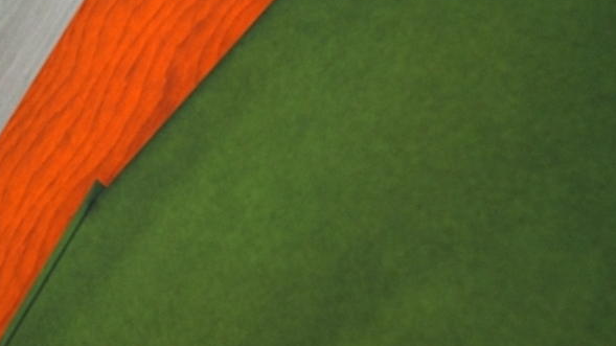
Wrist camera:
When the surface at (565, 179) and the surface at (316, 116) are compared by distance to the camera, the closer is the surface at (565, 179).
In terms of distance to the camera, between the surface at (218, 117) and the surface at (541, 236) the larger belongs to the surface at (218, 117).
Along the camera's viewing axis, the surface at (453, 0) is 187 millimetres out.
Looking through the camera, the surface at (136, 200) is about 223 millimetres away.
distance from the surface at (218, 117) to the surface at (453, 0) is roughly 67 millimetres
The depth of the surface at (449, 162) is 178 millimetres.
